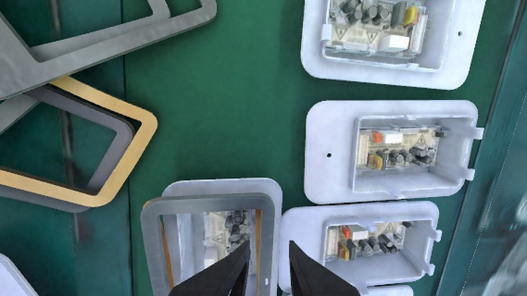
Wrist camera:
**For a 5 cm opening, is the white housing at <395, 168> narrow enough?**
No.

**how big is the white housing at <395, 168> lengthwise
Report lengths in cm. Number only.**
16.7

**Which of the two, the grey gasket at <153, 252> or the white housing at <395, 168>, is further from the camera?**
white housing

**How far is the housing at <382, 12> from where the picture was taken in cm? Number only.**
16.6

